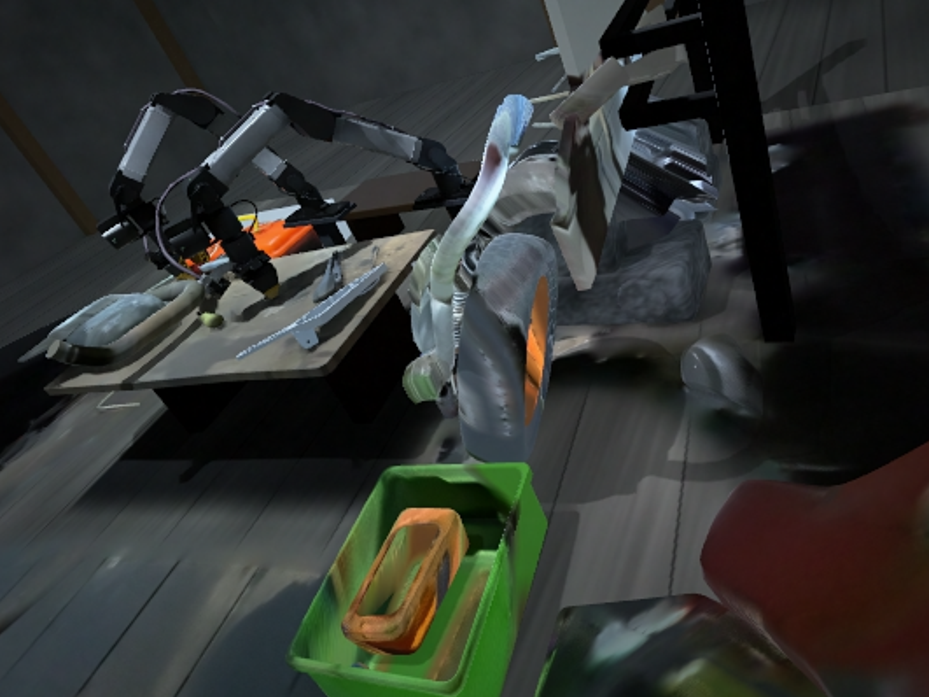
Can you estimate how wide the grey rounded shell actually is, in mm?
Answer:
158 mm
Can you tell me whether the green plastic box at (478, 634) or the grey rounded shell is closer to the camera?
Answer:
the green plastic box
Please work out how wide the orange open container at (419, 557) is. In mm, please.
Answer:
113 mm
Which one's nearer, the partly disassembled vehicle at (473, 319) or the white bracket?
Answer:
the partly disassembled vehicle
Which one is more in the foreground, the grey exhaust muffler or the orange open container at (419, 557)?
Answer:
the orange open container
